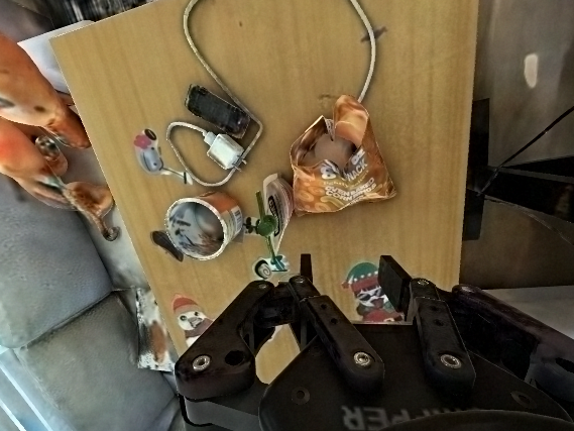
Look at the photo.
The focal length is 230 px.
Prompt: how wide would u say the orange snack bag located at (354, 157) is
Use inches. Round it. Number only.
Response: 3

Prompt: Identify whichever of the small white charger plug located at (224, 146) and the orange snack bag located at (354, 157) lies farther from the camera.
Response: small white charger plug

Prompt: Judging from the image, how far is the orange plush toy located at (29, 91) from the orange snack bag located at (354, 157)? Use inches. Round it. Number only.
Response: 37

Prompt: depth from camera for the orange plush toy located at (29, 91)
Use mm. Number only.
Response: 636

